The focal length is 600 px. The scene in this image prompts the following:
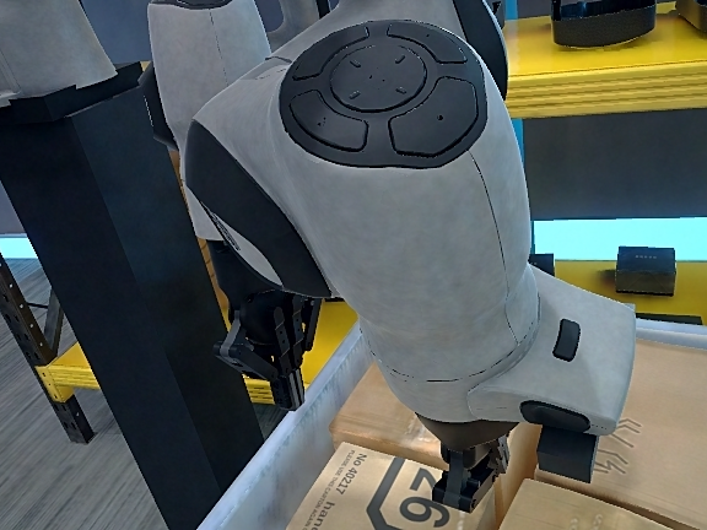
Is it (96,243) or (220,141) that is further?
(96,243)

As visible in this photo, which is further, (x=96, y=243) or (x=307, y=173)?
(x=96, y=243)

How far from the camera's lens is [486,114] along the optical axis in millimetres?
191

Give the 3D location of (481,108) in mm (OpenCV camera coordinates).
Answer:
(41, -50, 190)

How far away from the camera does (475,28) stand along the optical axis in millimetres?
288

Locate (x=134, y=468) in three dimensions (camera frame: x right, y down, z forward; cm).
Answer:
(-48.0, 44.7, 136.0)

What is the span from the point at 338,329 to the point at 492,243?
108.8cm

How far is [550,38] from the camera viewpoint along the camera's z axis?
0.919 meters

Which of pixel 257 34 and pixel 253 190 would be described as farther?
pixel 257 34

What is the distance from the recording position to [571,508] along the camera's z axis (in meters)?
0.442

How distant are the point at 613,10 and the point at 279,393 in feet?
2.944

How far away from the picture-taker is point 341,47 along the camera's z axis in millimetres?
207

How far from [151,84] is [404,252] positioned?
354mm

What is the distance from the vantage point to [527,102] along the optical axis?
747mm

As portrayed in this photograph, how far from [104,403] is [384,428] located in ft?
4.075

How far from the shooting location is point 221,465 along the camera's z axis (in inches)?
37.66

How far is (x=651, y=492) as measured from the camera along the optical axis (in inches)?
17.66
